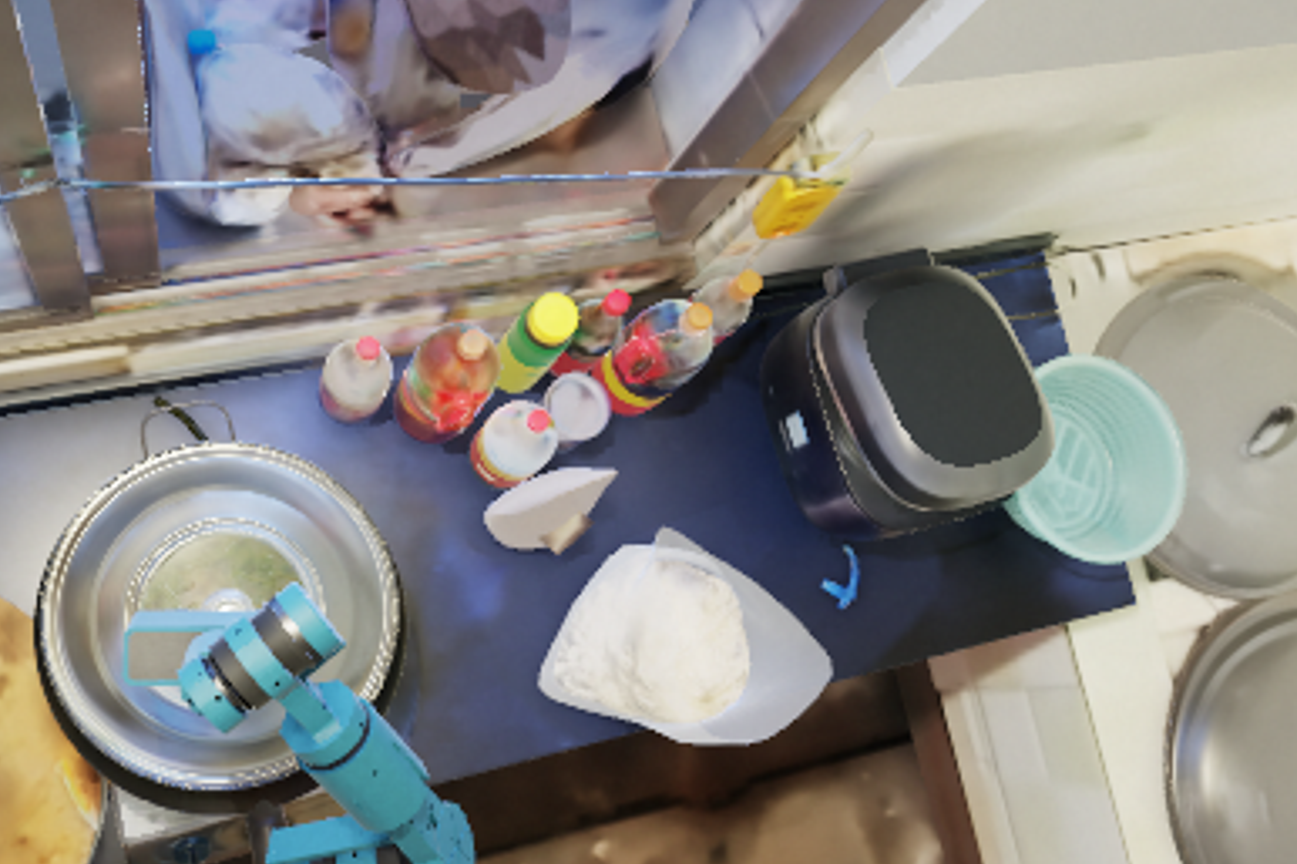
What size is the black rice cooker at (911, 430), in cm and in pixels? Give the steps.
Real size ≈ 34.0 cm
Endpoints: (855, 259), (943, 524)
Apparent size = √((943 - 855)² + (524 - 259)²) = 279 px
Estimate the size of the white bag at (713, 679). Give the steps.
Real size ≈ 29.4 cm
Endpoints: (581, 593), (786, 726)
Apparent size = √((786 - 581)² + (726 - 593)²) = 244 px
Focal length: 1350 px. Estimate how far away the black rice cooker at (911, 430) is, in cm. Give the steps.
Distance from the camera = focal length × real size / apparent size = 1350 × 34.0 / 279 = 164.5 cm
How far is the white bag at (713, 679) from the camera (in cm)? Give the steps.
Distance from the camera = focal length × real size / apparent size = 1350 × 29.4 / 244 = 162.7 cm
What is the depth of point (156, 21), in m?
1.43
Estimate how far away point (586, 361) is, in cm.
164.4
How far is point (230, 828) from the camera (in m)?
1.45
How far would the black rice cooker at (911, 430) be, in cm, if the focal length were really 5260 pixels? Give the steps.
Distance from the camera = focal length × real size / apparent size = 5260 × 34.0 / 279 = 641.0 cm
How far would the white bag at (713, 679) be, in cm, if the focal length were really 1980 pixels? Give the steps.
Distance from the camera = focal length × real size / apparent size = 1980 × 29.4 / 244 = 238.6 cm
